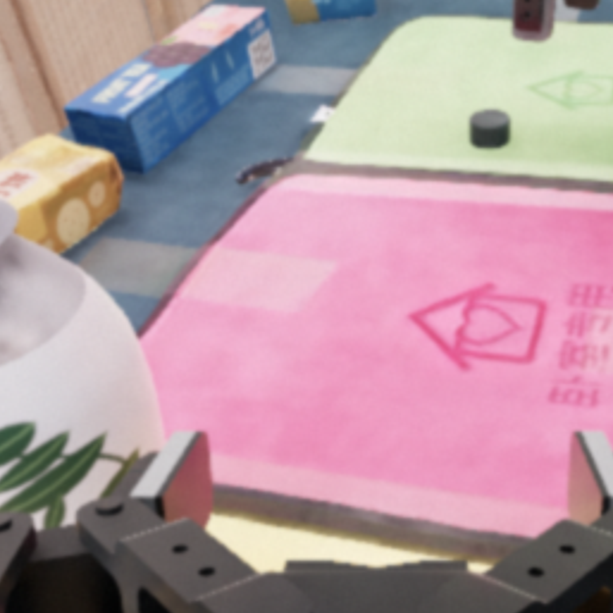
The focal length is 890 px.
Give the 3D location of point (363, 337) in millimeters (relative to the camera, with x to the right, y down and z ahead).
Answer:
(32, 18, 475)

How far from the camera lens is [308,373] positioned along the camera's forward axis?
0.46 meters

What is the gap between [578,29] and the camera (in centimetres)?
78.0

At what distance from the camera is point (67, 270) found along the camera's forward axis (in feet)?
0.77

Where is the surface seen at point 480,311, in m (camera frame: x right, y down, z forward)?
(0.096, 0.003, 0.478)

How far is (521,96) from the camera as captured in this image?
685mm

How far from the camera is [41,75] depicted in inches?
46.54

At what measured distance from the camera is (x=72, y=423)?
8.77 inches

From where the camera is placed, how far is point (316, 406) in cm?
43.7

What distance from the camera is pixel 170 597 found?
132 millimetres

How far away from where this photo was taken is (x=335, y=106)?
711mm
